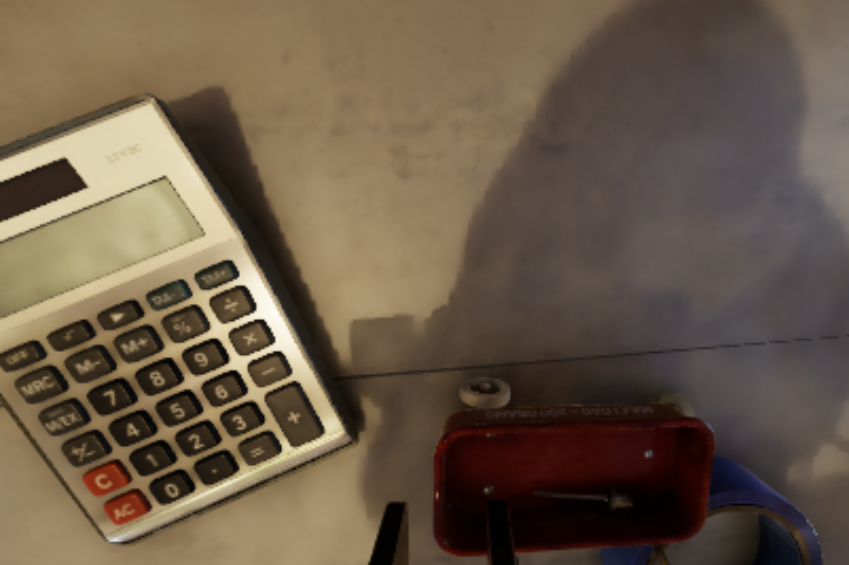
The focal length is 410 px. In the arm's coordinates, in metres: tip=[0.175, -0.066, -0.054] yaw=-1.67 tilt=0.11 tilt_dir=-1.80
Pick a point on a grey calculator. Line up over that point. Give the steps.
Grey calculator: pixel (189, 324)
Going straight down, the gripper lands at: (447, 479)
Offset right in the picture ≈ -0.091 m
Offset up in the picture ≈ 0.063 m
Picture right, in the arm's axes = (cos(yaw), sin(yaw)) = (cos(-1.67), sin(-1.67)) = (-0.099, -0.995)
Picture up, in the arm's axes = (-sin(yaw), cos(yaw)) = (0.995, -0.099)
Move = offset right · picture right + offset up · picture up = -0.091 · (-0.099, -0.995) + 0.063 · (0.995, -0.099) = (0.072, 0.084) m
New position = tip + move = (0.175, -0.066) + (0.072, 0.084) = (0.247, 0.018) m
Length of the move = √(0.072² + 0.084²) = 0.111 m
Lined up before the move (within 0.02 m)? 0.111 ≥ 0.02, so no
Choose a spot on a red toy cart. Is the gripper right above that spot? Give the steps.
Red toy cart: pixel (663, 470)
Going straight down, the gripper lands at: (447, 479)
Offset right in the picture ≈ 0.089 m
Offset up in the picture ≈ -0.002 m
Picture right, in the arm's axes = (cos(yaw), sin(yaw)) = (cos(-1.67), sin(-1.67)) = (-0.099, -0.995)
Picture up, in the arm's axes = (-sin(yaw), cos(yaw)) = (0.995, -0.099)
Move = offset right · picture right + offset up · picture up = 0.089 · (-0.099, -0.995) + (-0.002) · (0.995, -0.099) = (-0.011, -0.088) m
New position = tip + move = (0.175, -0.066) + (-0.011, -0.088) = (0.164, -0.154) m
Length of the move = √((-0.011)² + (-0.088)²) = 0.089 m
Lined up (within 0.02 m)? 0.089 ≥ 0.02, so no
